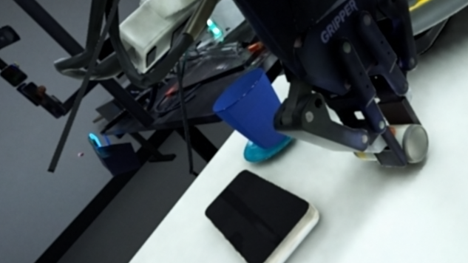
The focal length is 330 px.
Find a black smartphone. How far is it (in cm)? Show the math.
Pixel: (243, 221)
Edges: (233, 248), (285, 189)
Apparent size = sqrt((285 - 233)^2 + (248 - 189)^2) = 79 px
Physical size: about 7.1 cm
Depth = focal length * physical size / apparent size = 330 * 7.1 / 79 = 29.7 cm
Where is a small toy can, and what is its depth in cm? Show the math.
Pixel: (407, 134)
Edges: (405, 124), (423, 158)
Apparent size = sqrt((423 - 405)^2 + (158 - 124)^2) = 38 px
Physical size: about 2.9 cm
Depth = focal length * physical size / apparent size = 330 * 2.9 / 38 = 25.2 cm
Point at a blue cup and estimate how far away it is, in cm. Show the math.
Pixel: (254, 92)
Edges: (237, 131), (275, 93)
Apparent size = sqrt((275 - 237)^2 + (131 - 93)^2) = 54 px
Physical size: about 6.5 cm
Depth = focal length * physical size / apparent size = 330 * 6.5 / 54 = 39.7 cm
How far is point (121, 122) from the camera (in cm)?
133.7
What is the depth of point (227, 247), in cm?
33.6
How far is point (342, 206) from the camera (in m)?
0.27
